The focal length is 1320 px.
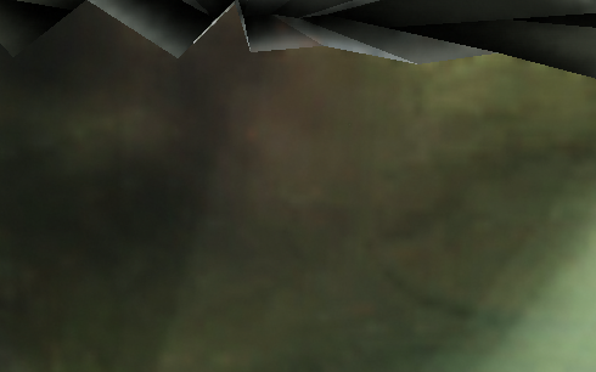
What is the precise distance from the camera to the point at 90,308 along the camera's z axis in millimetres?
75

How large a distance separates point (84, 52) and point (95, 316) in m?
0.015

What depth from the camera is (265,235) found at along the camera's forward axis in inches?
2.79

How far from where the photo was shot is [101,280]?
74 millimetres

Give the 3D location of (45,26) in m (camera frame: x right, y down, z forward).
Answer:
(-0.014, -0.009, 0.072)

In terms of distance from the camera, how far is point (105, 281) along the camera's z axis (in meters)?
0.074

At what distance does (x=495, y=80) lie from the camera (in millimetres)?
67

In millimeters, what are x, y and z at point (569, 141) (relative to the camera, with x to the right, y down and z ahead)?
(14, -2, 68)

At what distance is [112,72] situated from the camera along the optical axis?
0.069 meters

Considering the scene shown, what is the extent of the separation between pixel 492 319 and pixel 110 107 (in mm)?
23

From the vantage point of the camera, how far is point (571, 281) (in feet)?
0.227

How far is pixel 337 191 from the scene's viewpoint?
69 mm

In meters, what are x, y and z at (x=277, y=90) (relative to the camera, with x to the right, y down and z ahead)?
(-0.001, -0.005, 0.068)

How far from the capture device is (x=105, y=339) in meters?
0.075
